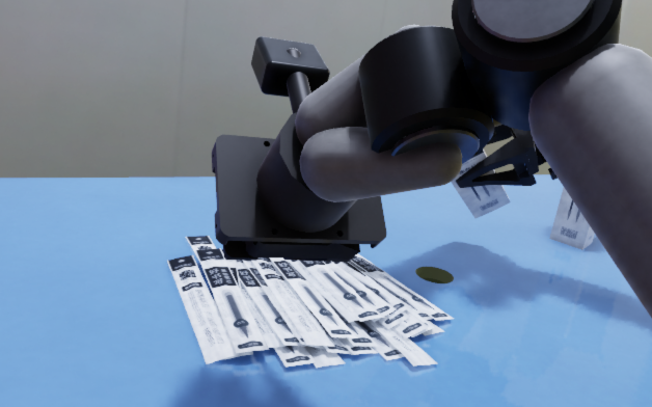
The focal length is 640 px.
So how far away from us is point (356, 191) in this picture, in cm? Round it. Leave out the unit.

31

Ranking point (577, 42) and point (420, 160) by distance from the camera, which comes out farther?

point (420, 160)

Guess how far point (488, 12) is from the lens. (Unit: cm) Round it. Leave out the unit.

25

Camera-to-point (394, 64) range, in cm? Round it. Leave out the unit.

29

Is point (201, 336) farther from the camera than point (362, 131), or is it the other way around?

point (201, 336)

